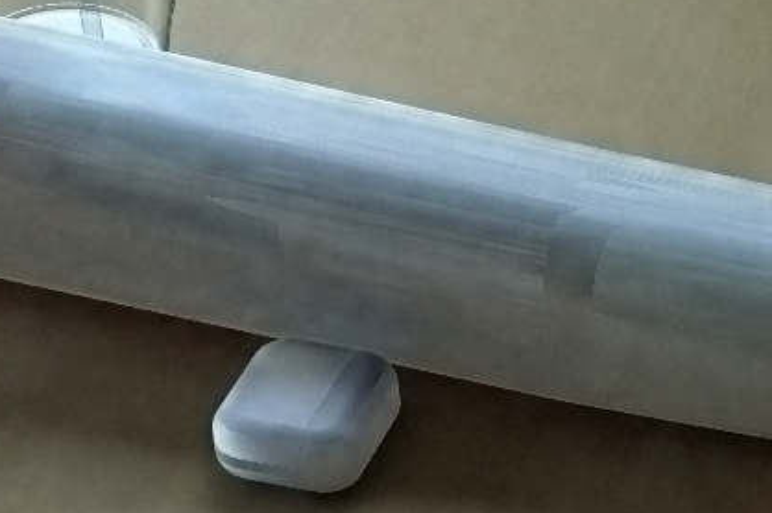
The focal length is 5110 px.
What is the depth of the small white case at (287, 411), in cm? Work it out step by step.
Actual size ≈ 4.9 cm
Edges: (225, 400), (389, 429)
Apparent size = sqrt((389 - 225)^2 + (429 - 400)^2) = 167 px
Depth = focal length * actual size / apparent size = 5110 * 4.9 / 167 = 149.9 cm
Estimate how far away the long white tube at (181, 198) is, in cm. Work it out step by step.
Actual size ≈ 7.6 cm
Edges: (157, 311), (212, 62)
Apparent size = sqrt((212 - 157)^2 + (311 - 62)^2) = 255 px
Depth = focal length * actual size / apparent size = 5110 * 7.6 / 255 = 152.3 cm
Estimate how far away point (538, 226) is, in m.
1.468
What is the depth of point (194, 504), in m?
1.466
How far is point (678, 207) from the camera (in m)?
1.470
